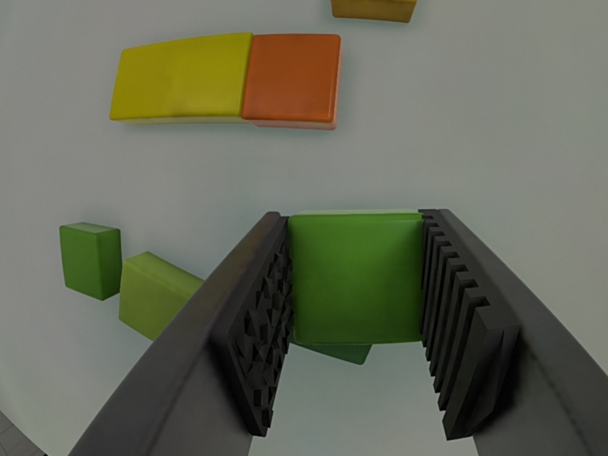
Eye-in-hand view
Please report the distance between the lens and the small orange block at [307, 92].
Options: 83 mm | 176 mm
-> 83 mm
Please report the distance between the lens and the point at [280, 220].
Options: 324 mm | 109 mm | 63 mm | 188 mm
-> 63 mm
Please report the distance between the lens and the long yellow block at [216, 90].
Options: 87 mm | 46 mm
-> 87 mm
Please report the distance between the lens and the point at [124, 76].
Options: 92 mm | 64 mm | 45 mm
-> 92 mm
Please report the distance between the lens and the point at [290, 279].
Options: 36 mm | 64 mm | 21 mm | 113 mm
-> 64 mm
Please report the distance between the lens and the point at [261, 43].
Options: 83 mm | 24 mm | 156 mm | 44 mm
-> 83 mm
